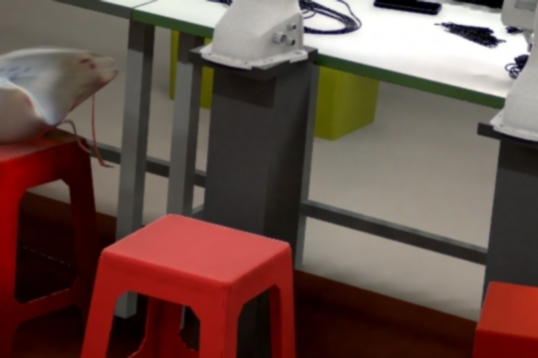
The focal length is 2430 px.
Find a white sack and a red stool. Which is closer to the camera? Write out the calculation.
White sack: at (62, 76), depth ≈ 494.4 cm
Red stool: at (242, 266), depth ≈ 444.6 cm
Compare the depths: 444.6 < 494.4
Answer: red stool
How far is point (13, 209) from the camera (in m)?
4.913
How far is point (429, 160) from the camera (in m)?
6.587
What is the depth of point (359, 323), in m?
5.426
